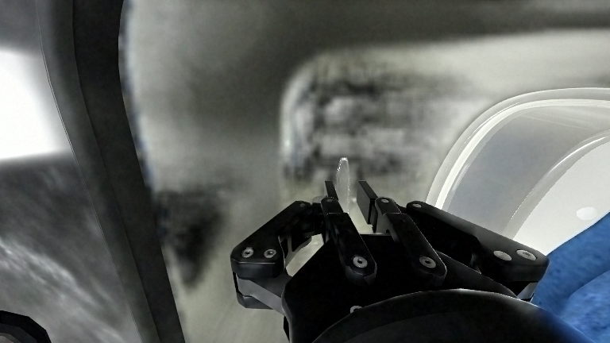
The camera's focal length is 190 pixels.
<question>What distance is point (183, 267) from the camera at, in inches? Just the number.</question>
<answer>2.8</answer>
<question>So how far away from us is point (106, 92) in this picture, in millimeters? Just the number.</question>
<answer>44</answer>
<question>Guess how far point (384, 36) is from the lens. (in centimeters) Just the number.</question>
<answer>11.8</answer>
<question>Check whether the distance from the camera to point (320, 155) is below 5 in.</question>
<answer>nope</answer>
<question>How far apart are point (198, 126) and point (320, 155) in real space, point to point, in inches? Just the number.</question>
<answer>4.7</answer>
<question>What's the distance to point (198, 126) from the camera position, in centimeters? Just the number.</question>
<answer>7.4</answer>
